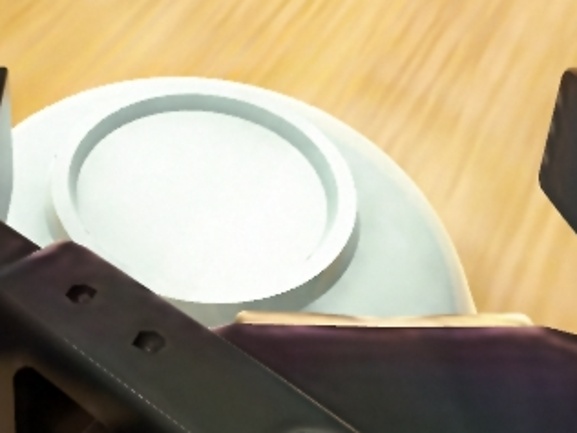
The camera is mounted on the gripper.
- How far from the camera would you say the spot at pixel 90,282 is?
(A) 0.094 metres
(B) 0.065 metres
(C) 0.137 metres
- A
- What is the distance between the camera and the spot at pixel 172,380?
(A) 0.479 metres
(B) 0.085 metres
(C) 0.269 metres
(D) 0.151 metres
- B
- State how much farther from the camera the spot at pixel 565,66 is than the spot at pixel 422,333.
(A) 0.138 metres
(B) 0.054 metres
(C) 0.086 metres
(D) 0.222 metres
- D
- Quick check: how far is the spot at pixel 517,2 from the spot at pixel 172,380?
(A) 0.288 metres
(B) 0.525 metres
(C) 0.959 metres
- A
